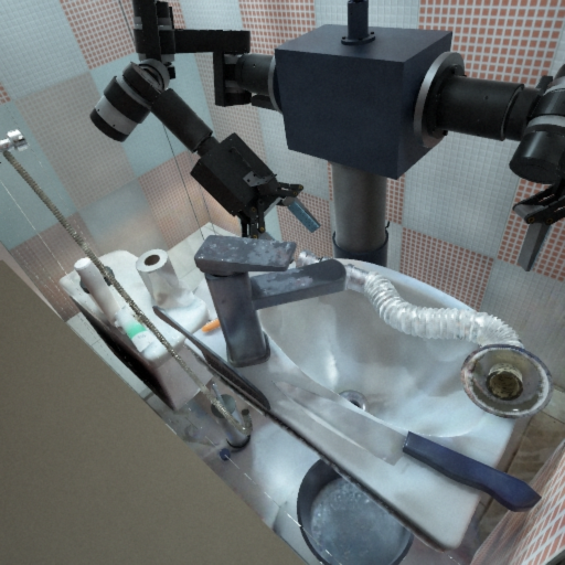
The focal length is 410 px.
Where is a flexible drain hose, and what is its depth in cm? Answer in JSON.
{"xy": [524, 392], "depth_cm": 47.4}
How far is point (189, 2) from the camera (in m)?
1.703
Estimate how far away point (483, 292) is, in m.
1.577
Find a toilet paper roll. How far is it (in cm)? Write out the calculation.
Position in the image: (167, 281)
Endpoints: (144, 252), (180, 306)
Span in the image = sqrt((180 - 144)^2 + (306 - 252)^2) = 65 px
True span: about 18.2 cm
Depth = focal length * true span / span in the image = 410 * 18.2 / 65 = 114.8 cm
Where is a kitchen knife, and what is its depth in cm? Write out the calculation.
Position in the image: (473, 470)
Endpoints: (398, 461), (409, 431)
Span in the image = sqrt((409 - 398)^2 + (461 - 431)^2) = 32 px
True span: about 3.5 cm
Depth = focal length * true span / span in the image = 410 * 3.5 / 32 = 44.8 cm
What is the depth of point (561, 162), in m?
0.445
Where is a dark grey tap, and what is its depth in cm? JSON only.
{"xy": [243, 342], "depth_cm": 55.2}
